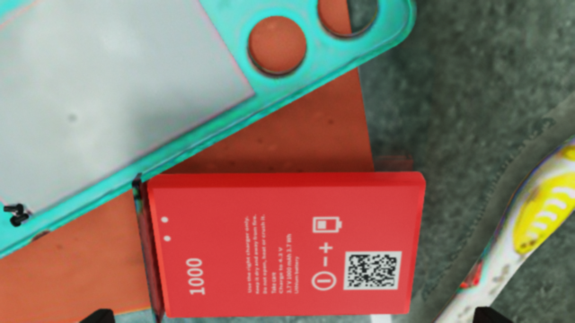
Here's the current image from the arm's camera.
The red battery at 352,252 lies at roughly 12.3 centimeters from the camera.
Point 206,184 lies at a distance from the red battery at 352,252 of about 4.0 centimeters.
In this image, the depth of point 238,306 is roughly 13.1 centimeters.
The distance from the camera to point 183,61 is 10.6 centimeters.
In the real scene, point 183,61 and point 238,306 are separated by 6.6 centimeters, point to point.
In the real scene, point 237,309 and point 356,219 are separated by 4.1 centimeters, point to point.
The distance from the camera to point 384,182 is 11.5 centimeters.
